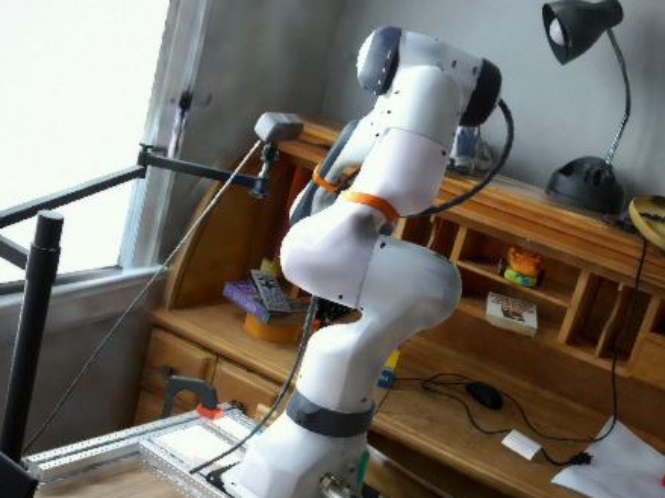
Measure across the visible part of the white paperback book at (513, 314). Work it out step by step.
Physical size ≈ 10.5 cm
Opposite edges: (486, 307), (536, 321)
Size in the image = √((536 − 486)² + (321 − 307)²) = 52 px
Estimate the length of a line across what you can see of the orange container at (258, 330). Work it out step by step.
Physical size ≈ 11.5 cm
Opposite edges: (243, 324), (296, 336)
Size in the image = √((296 − 243)² + (336 − 324)²) = 54 px
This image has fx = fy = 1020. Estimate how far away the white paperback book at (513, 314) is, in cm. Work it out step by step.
Depth = focal length × physical size ÷ size in the image = 1020 × 10.5 ÷ 52 = 206.0 cm
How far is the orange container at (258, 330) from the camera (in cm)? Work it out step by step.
Depth = focal length × physical size ÷ size in the image = 1020 × 11.5 ÷ 54 = 217.2 cm
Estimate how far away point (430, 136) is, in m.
1.389
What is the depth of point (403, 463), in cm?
205.0
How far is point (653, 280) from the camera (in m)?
1.922
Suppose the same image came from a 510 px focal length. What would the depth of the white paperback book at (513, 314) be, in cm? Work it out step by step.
Depth = focal length × physical size ÷ size in the image = 510 × 10.5 ÷ 52 = 103.0 cm
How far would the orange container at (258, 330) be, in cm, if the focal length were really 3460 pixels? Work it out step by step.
Depth = focal length × physical size ÷ size in the image = 3460 × 11.5 ÷ 54 = 736.9 cm
